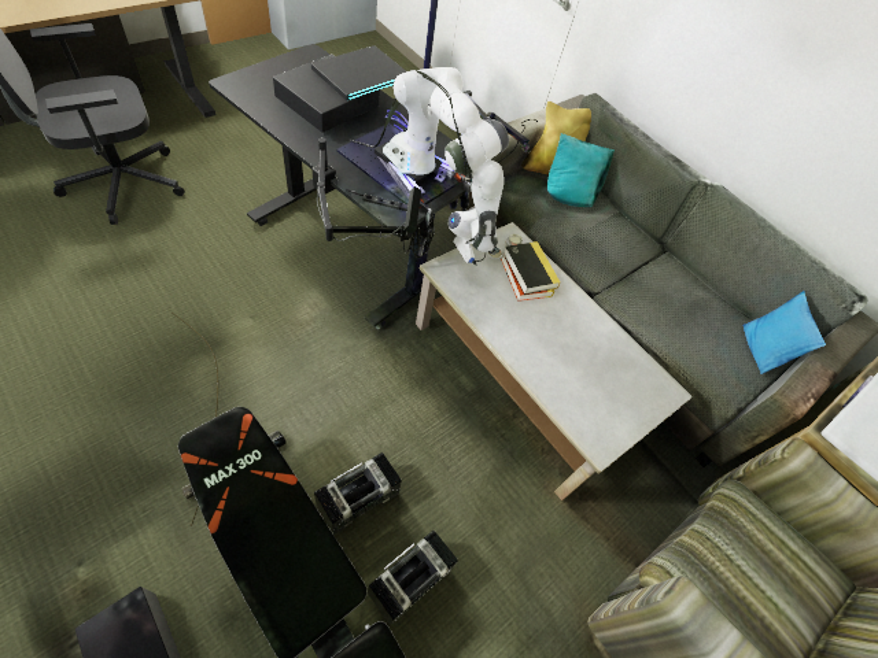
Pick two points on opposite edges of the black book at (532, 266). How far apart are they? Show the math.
True size: about 16.4 cm
Endpoints: (514, 276), (547, 259)
Size in pixels = sqrt((547 - 514)^2 + (276 - 259)^2) = 37 px
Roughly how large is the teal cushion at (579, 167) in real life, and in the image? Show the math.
True size: about 31.0 cm
Endpoints: (568, 205), (587, 142)
Size in pixels = sqrt((587 - 568)^2 + (205 - 142)^2) = 66 px
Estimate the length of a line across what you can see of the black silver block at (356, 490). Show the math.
True size: about 16.9 cm
Endpoints: (345, 472), (369, 509)
Size in pixels = sqrt((369 - 345)^2 + (509 - 472)^2) = 44 px
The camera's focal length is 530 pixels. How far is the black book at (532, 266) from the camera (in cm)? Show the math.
Depth = focal length * true size / size in pixels = 530 * 16.4 / 37 = 234.9 cm
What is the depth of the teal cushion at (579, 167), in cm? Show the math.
Depth = focal length * true size / size in pixels = 530 * 31.0 / 66 = 248.9 cm
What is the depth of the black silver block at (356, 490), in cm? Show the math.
Depth = focal length * true size / size in pixels = 530 * 16.9 / 44 = 203.6 cm
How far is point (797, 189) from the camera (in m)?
2.28
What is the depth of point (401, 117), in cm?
240.1
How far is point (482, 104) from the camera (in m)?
3.64
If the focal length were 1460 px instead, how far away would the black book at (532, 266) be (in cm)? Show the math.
Depth = focal length * true size / size in pixels = 1460 * 16.4 / 37 = 647.1 cm
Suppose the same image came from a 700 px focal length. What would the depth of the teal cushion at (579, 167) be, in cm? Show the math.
Depth = focal length * true size / size in pixels = 700 * 31.0 / 66 = 328.8 cm
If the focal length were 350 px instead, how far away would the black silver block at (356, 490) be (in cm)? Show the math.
Depth = focal length * true size / size in pixels = 350 * 16.9 / 44 = 134.4 cm
